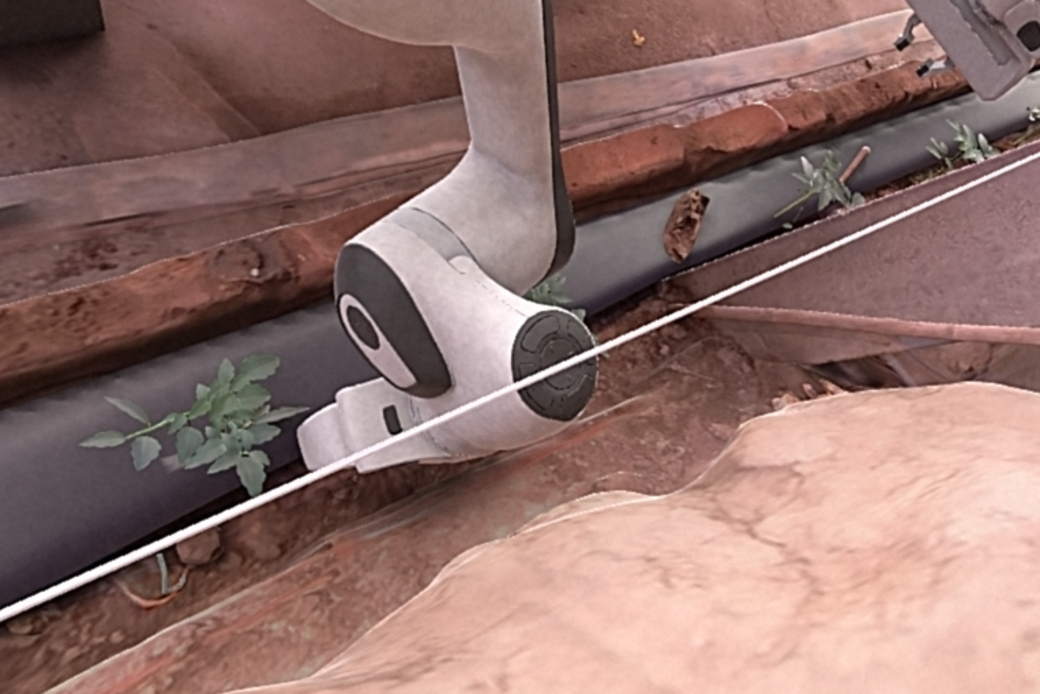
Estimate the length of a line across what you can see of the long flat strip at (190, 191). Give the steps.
Actual span ≈ 7.1 cm
Endpoints: (184, 151), (195, 218)
Span in the image = √((195 - 184)² + (218 - 151)²) = 68 px
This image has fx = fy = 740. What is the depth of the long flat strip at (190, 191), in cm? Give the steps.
Distance = focal length · actual span / span in the image = 740 · 7.1 / 68 = 77.3 cm
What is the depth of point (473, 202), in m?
0.482
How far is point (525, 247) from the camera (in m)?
0.500
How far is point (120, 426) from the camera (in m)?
0.584
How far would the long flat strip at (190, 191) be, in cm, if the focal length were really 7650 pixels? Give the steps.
Distance = focal length · actual span / span in the image = 7650 · 7.1 / 68 = 798.8 cm
